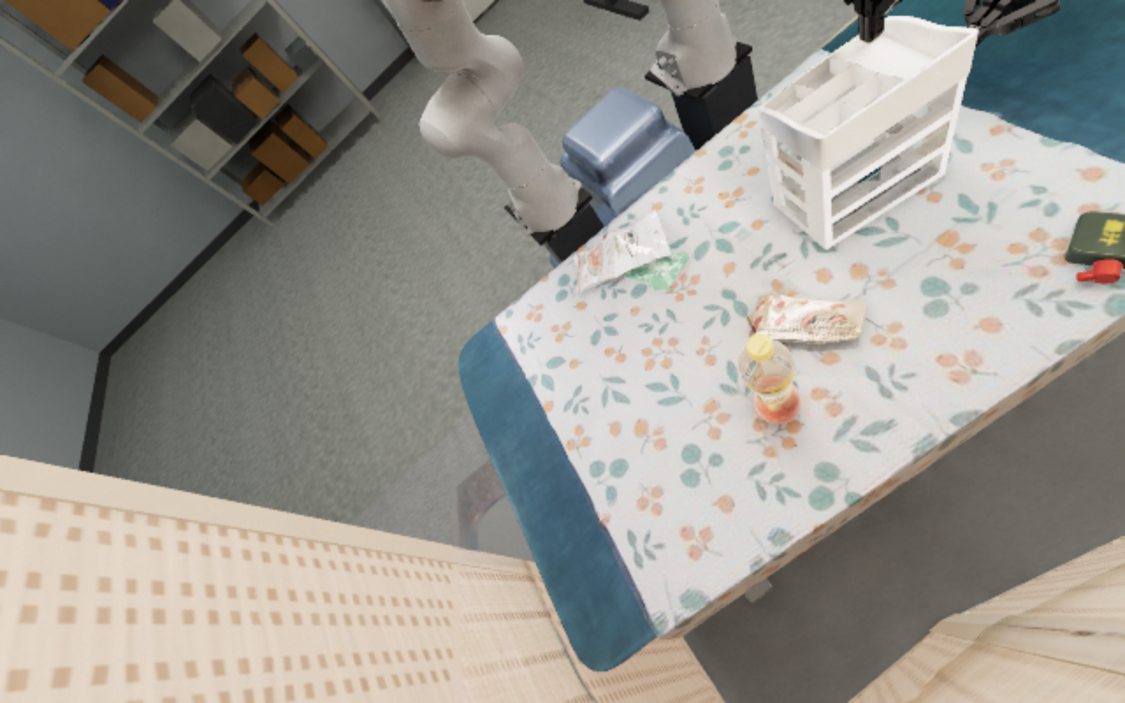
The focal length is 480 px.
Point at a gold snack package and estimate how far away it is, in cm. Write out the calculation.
Position in the image: (804, 313)
Edge pixels: (804, 342), (807, 298)
Apparent span = sqrt((807 - 804)^2 + (342 - 298)^2) = 44 px
Actual span: about 7.1 cm
Depth = focal length * actual span / apparent span = 480 * 7.1 / 44 = 77.5 cm
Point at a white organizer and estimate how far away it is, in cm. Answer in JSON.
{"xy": [934, 76], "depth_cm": 61.6}
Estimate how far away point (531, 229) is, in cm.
117.6
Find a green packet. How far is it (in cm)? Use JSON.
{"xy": [661, 266], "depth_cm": 96.5}
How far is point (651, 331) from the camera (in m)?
0.917
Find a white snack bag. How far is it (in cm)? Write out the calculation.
Position in the image: (596, 271)
Edge pixels: (576, 267), (663, 232)
Apparent span = sqrt((663 - 576)^2 + (267 - 232)^2) = 94 px
Actual span: about 20.4 cm
Depth = focal length * actual span / apparent span = 480 * 20.4 / 94 = 104.2 cm
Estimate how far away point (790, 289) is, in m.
0.825
